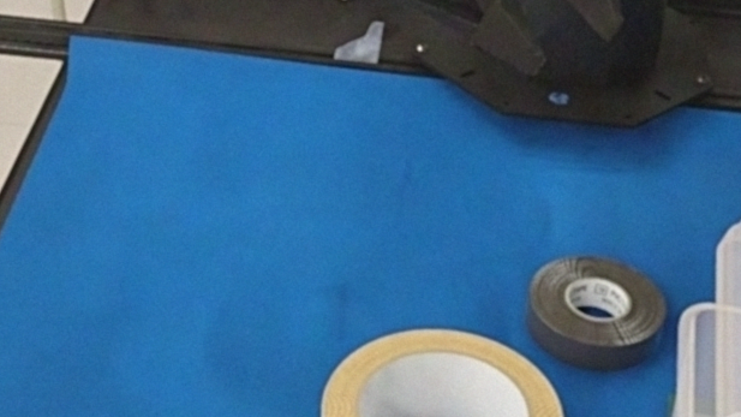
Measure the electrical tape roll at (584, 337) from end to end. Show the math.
Physical span ≈ 7.5 cm
Opposite edges: (527, 296), (661, 330)
Span in pixels = √((661 − 527)² + (330 − 296)²) = 138 px
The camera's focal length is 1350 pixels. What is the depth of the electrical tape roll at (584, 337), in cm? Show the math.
Depth = focal length × physical span ÷ span in pixels = 1350 × 7.5 ÷ 138 = 73.4 cm
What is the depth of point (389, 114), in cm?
88.1
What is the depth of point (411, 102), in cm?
88.9
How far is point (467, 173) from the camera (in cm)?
84.8
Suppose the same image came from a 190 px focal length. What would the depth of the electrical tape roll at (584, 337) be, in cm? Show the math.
Depth = focal length × physical span ÷ span in pixels = 190 × 7.5 ÷ 138 = 10.3 cm
